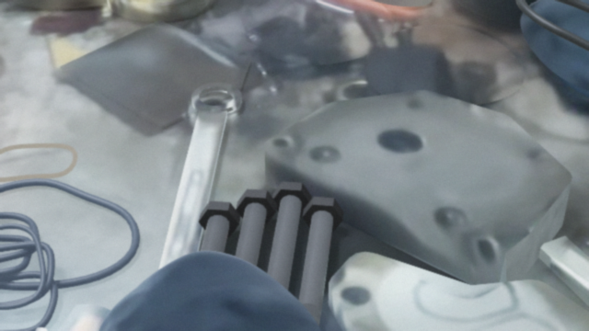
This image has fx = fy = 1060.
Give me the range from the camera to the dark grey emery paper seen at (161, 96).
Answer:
574 mm
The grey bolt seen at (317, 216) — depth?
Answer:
472 mm
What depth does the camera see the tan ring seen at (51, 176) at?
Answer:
515 mm
